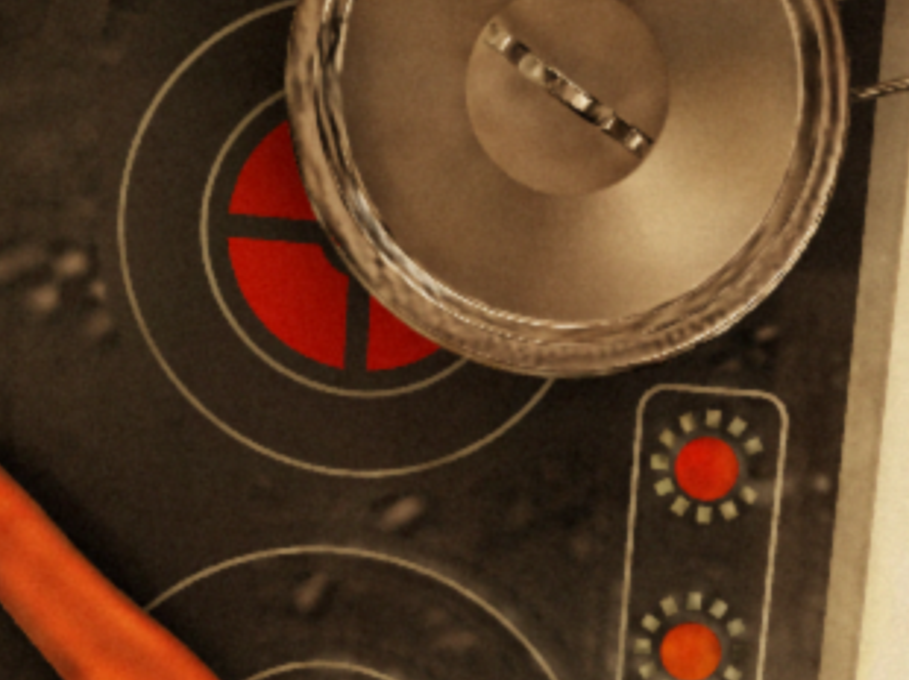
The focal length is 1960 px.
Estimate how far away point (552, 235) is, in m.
0.345
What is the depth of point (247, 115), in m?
0.370
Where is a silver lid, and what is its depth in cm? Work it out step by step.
Position in the image: (620, 83)
Endpoints: (290, 117), (846, 117)
Size in the image = 846 − 290 = 556 px
Actual size ≈ 9.7 cm
Depth = focal length × actual size / size in the image = 1960 × 9.7 / 556 = 34.2 cm
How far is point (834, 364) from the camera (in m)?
0.378
